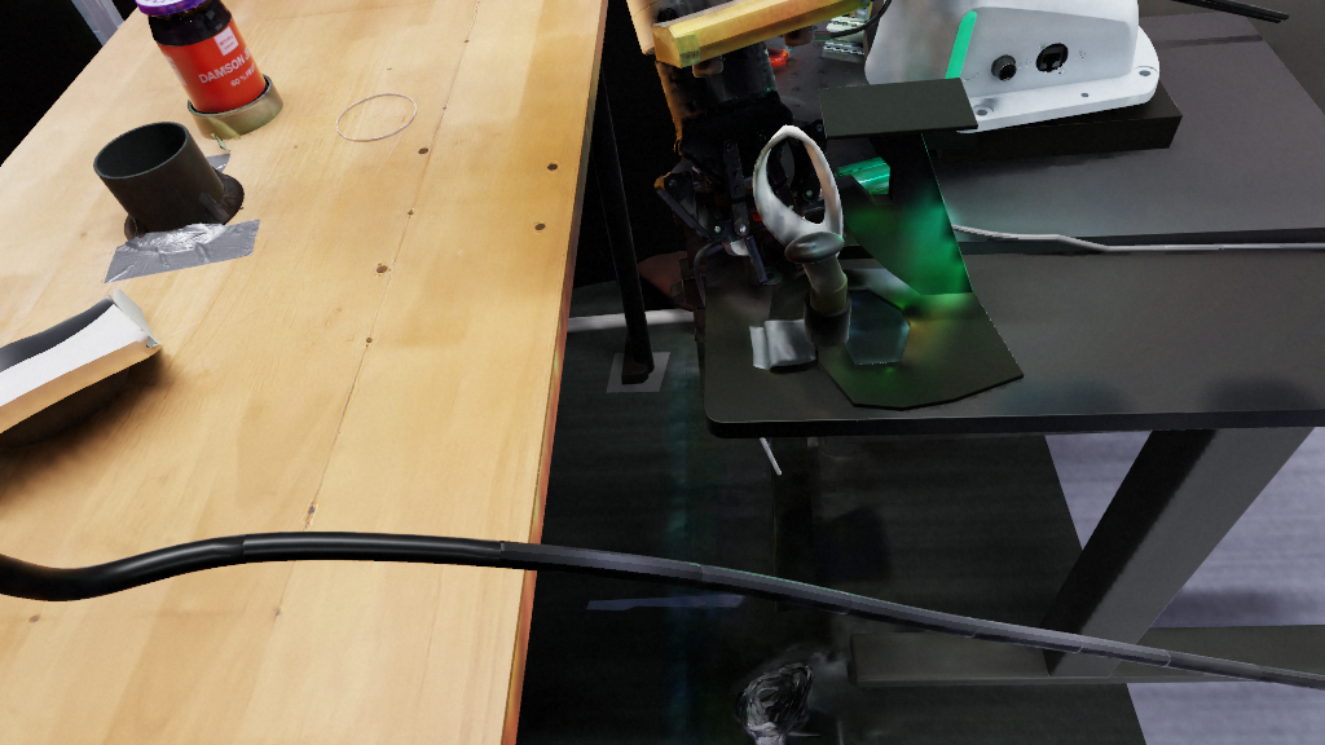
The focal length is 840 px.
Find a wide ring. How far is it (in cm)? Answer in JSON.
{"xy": [237, 126], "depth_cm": 81.6}
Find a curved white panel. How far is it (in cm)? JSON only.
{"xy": [76, 349], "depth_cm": 55.1}
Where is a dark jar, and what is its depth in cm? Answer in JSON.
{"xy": [202, 51], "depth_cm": 76.3}
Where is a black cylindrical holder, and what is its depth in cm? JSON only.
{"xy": [162, 220], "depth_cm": 71.3}
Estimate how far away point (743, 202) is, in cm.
60.1
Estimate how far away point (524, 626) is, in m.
0.48
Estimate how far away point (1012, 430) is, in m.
0.55
